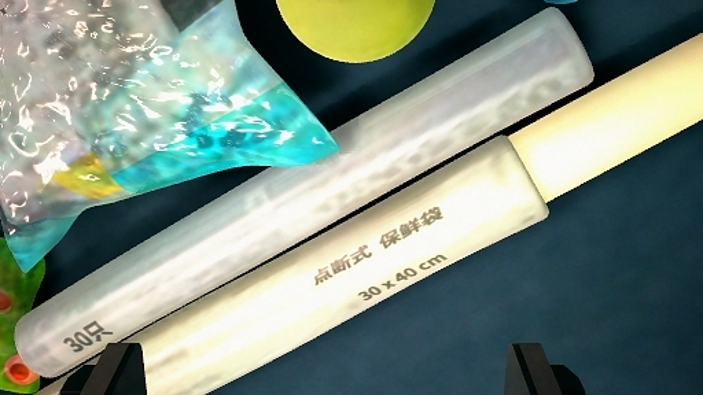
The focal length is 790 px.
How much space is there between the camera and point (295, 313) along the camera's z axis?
378 mm

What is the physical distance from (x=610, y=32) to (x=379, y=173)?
4.96 inches

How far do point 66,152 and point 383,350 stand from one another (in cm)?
19.3

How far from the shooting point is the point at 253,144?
1.103ft

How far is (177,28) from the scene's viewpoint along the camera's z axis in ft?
1.041

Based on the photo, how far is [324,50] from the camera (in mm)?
317

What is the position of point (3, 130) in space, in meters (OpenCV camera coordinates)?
(-0.147, -0.028, 0.333)

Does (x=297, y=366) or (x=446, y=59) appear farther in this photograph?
(x=297, y=366)

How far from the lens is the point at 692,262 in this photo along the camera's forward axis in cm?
40.5

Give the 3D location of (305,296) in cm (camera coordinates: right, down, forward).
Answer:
(-2.2, 4.7, 37.5)

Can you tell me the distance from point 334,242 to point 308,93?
0.072 meters

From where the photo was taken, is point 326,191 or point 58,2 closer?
point 58,2

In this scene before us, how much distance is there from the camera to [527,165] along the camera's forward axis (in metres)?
0.356

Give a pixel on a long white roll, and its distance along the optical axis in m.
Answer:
(448, 206), 0.360 m

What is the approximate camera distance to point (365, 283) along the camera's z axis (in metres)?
0.372

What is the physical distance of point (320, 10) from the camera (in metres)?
0.299
